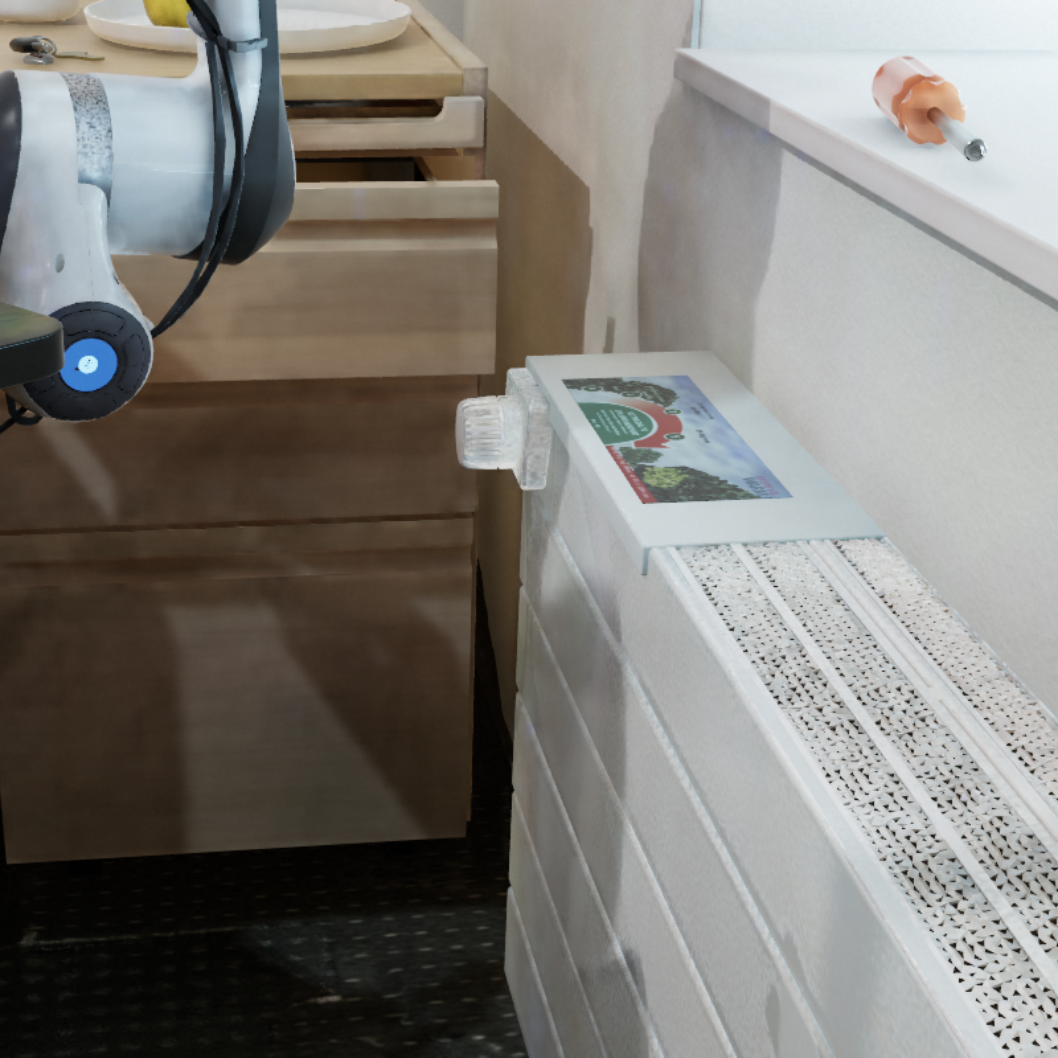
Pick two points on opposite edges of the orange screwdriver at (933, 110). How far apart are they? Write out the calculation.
True size: about 3.1 cm
Edges: (907, 137), (957, 87)
Apparent size = sqrt((957 - 907)^2 + (137 - 87)^2) = 71 px
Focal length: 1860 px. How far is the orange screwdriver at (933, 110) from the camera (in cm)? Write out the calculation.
Distance from the camera = focal length * true size / apparent size = 1860 * 3.1 / 71 = 81.2 cm
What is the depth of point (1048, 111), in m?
0.961
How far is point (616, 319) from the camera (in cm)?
138.7
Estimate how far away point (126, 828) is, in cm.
154.2
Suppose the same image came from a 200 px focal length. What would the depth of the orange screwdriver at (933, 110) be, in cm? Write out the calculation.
Distance from the camera = focal length * true size / apparent size = 200 * 3.1 / 71 = 8.7 cm
